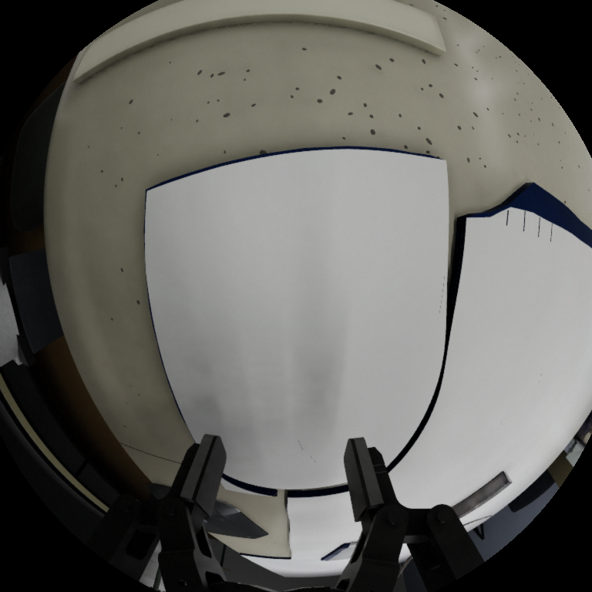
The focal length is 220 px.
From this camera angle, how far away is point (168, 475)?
0.644 ft

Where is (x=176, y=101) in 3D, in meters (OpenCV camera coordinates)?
(-0.073, -0.118, 0.086)

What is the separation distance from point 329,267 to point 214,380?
96 mm

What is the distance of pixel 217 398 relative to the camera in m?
0.132

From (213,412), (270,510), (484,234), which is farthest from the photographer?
(270,510)

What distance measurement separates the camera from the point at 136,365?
0.140 metres

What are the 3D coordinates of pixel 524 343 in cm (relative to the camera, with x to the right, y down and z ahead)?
(20.2, 4.2, 12.2)

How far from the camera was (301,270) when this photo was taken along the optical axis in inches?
4.22

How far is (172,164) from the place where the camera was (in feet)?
0.326

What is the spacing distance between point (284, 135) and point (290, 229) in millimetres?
53

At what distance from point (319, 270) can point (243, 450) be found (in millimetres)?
154

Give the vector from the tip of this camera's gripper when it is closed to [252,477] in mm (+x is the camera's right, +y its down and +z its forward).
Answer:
(-36, 100, 76)

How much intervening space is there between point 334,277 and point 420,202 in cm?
6.1

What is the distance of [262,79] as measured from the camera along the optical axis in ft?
0.277

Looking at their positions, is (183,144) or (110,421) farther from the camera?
(110,421)

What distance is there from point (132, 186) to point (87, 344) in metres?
0.145

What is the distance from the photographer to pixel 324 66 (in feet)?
0.265

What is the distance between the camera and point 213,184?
0.311ft

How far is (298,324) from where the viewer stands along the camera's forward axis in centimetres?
11.5

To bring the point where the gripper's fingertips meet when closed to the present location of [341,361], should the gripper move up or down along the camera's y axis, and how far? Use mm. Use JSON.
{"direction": "up", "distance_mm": 37}

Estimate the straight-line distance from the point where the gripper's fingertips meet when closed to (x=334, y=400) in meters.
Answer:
0.053

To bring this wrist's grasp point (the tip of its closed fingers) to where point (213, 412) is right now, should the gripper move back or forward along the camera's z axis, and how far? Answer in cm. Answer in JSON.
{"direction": "forward", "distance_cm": 4.8}

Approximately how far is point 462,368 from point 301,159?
16.9 cm

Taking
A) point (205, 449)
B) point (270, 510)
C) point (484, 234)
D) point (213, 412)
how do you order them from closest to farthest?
point (205, 449)
point (484, 234)
point (213, 412)
point (270, 510)

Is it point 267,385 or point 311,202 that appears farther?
point 267,385

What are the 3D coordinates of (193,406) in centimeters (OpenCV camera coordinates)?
(-7.3, 7.9, 13.6)

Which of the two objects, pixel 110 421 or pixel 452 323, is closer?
pixel 452 323
